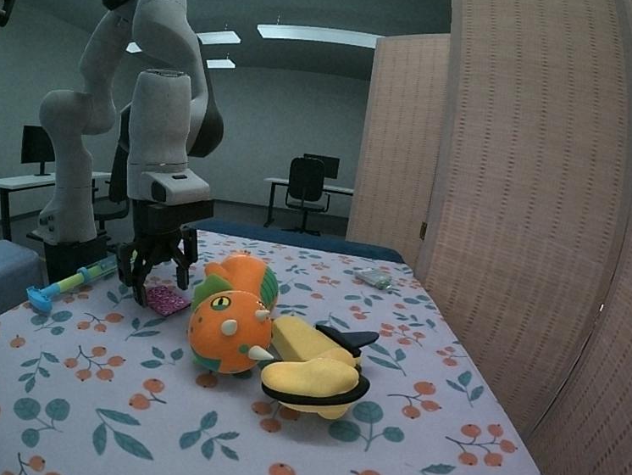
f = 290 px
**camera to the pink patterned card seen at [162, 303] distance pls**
Roughly 0.406 m from the viewpoint.

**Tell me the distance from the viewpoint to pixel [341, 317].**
Roughly 0.481 m.

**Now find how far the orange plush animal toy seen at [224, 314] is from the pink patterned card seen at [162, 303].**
Around 0.206 m.

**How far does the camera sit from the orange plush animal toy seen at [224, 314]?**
Somewhere near 0.271 m.

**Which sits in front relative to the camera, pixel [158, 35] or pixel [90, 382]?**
Pixel [90, 382], I think.

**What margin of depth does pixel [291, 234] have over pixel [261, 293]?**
By about 0.665 m.

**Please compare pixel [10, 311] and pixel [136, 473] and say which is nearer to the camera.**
Going with pixel [136, 473].

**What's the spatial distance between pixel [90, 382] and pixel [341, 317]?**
Just about 0.390 m.

